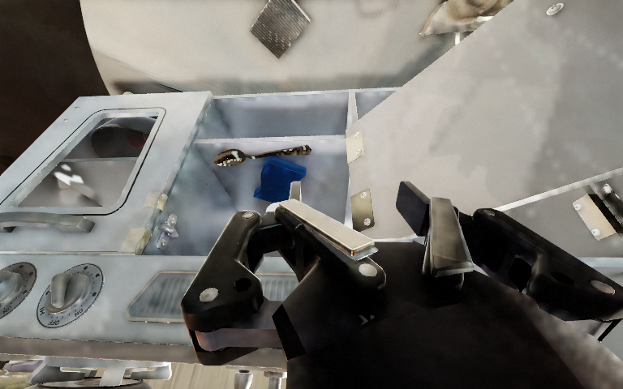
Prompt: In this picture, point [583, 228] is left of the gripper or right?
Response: right

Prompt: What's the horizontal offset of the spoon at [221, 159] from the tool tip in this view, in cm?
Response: left 16.2 cm

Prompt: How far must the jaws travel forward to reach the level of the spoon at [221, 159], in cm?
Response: ~19.7 cm

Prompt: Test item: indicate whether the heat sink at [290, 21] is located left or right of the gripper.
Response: left

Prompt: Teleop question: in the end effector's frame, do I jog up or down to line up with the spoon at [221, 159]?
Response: down

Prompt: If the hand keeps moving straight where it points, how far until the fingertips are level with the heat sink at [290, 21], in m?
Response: ~0.287 m

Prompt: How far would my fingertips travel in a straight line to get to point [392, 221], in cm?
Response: ~6.3 cm

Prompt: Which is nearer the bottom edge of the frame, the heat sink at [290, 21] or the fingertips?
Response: the fingertips

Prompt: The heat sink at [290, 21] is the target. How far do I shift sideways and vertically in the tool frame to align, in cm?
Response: left 5.0 cm, then up 15.8 cm

